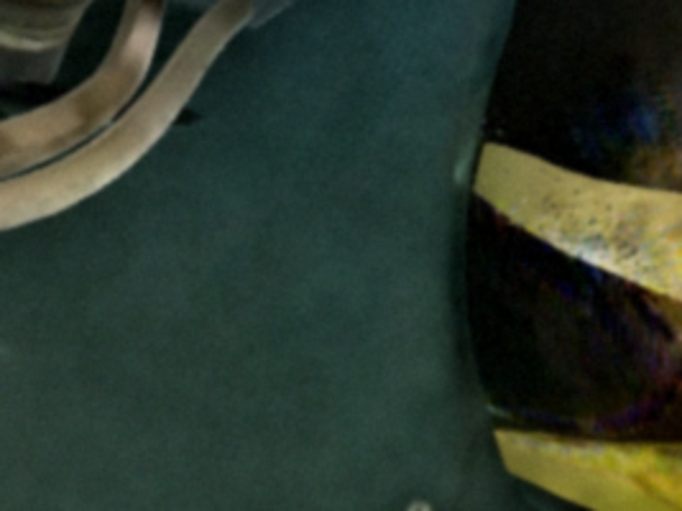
Q: Depth-wise, which is further back, the spot at (512,399) or the spot at (187,113)? Answer in a sentence.
A: The spot at (512,399) is farther.
Q: How much distance separates the camera from the spot at (269,269)? Round it. Tell me briefly.
A: Estimated at 0.09 m.
Q: What's the camera depth reading for the spot at (466,19)? Round it. Tell me briefly.
A: Roughly 0.10 m from the viewpoint.
Q: Find the distance between the spot at (157,502) and the camera. Round it. Tell me briefly.
A: Close to 0.08 m.
Q: Is distance camera to the spot at (197,486) smaller than 0.04 m? (yes/no)
A: no
Q: How far from the camera would you say the spot at (88,461) is? Round it. Answer in a sentence.
A: The spot at (88,461) sits about 0.08 m away.
